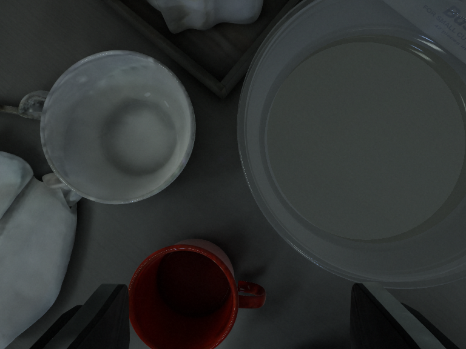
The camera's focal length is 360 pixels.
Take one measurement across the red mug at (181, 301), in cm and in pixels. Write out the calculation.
Physical size ≈ 10.0 cm
Endpoints: (140, 339), (229, 259)
Size in the image = √((229 − 140)² + (339 − 259)²) = 120 px
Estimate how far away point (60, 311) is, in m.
0.372
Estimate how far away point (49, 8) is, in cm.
38.7
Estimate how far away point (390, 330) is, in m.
0.078
